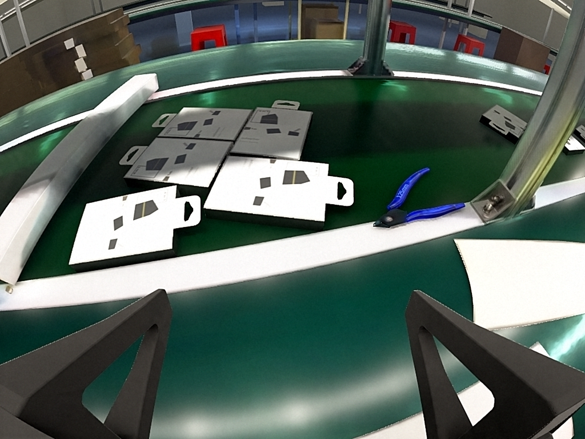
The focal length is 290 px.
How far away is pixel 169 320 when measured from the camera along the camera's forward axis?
0.349 ft

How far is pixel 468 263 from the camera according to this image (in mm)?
271

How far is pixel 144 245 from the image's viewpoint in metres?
0.27

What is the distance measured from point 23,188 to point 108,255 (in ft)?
0.68

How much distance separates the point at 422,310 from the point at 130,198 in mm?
335

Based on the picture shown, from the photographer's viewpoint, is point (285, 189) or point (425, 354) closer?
point (425, 354)

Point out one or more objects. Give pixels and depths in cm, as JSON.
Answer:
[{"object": "white sheet", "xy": [539, 278], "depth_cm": 25.3}, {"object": "white box", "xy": [113, 240], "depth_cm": 27.2}, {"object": "blue handled cutters", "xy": [397, 219], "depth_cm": 30.4}]

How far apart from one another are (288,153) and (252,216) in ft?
0.36

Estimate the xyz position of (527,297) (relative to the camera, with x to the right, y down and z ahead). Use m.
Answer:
(0.265, 0.088, 0.239)

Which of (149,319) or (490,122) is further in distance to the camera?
(490,122)

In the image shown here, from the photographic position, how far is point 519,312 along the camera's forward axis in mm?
229

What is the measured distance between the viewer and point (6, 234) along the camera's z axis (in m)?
0.23

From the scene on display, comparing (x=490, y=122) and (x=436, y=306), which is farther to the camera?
(x=490, y=122)

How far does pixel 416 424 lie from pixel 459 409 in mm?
141

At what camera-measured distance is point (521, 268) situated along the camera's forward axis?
264mm

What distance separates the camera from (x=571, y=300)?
0.23 m

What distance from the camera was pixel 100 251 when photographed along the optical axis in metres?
0.26

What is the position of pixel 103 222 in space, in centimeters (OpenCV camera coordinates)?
(-22.3, 0.4, 28.8)
